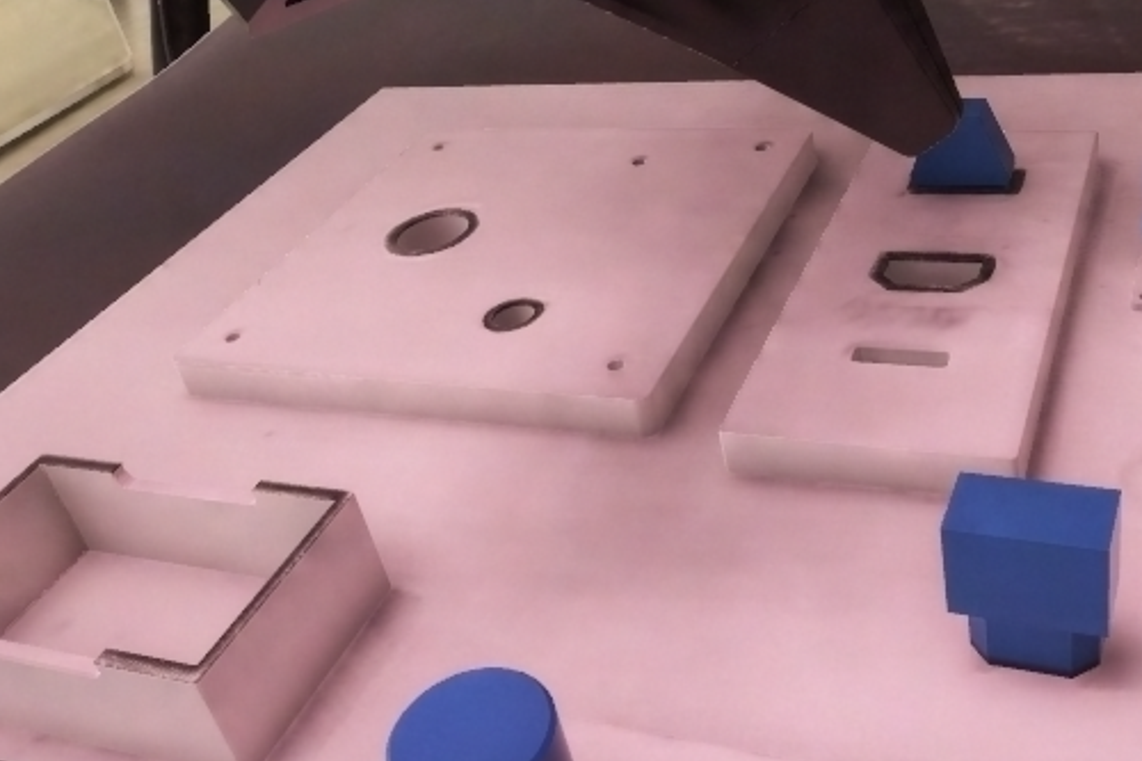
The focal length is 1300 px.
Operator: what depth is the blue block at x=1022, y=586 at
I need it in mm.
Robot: 166 millimetres
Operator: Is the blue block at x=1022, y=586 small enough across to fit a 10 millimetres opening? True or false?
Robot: false
